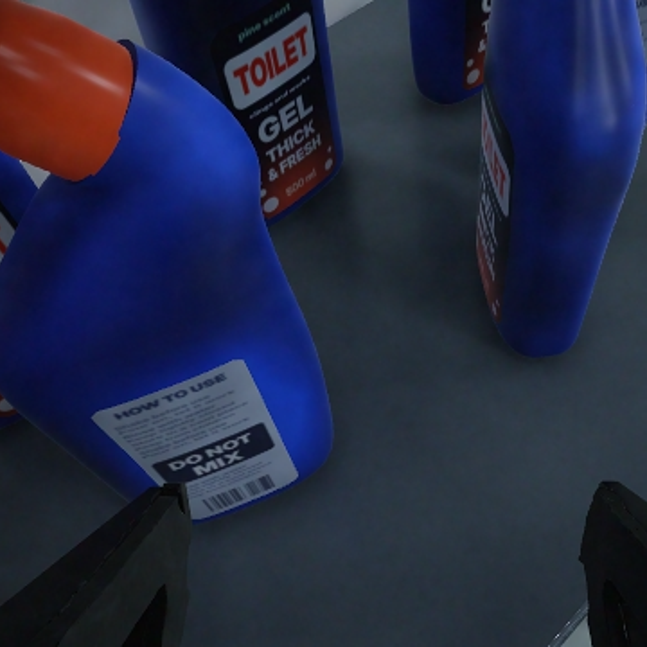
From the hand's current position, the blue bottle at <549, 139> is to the right.
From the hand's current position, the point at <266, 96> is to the left.
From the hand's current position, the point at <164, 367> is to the left.
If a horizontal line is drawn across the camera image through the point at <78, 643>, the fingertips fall above it.
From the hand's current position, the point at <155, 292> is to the left.
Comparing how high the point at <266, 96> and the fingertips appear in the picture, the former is higher.
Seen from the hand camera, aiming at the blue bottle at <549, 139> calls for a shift up.
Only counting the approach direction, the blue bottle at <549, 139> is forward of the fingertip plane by 6 inches.
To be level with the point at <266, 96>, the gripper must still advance 10 inches.
